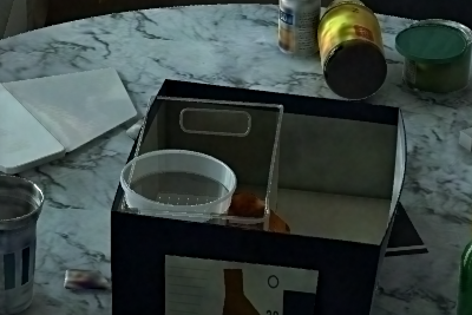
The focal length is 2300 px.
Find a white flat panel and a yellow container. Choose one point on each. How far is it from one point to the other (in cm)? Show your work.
White flat panel: at (61, 109), depth ≈ 273.6 cm
Yellow container: at (364, 76), depth ≈ 278.5 cm
Offset across the image ≈ 36.2 cm
Depth offset = 278.5 − 273.6 = 4.9 cm
Total distance = √(offset across the image² + depth offset²) = √(36.2² + 4.9²) = 36.5 cm
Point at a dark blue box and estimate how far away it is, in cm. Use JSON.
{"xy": [348, 236], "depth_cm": 252.6}
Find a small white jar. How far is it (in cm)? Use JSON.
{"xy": [303, 14], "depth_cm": 286.6}
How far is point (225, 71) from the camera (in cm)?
285.3
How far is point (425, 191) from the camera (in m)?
2.625
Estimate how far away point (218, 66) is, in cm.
286.3
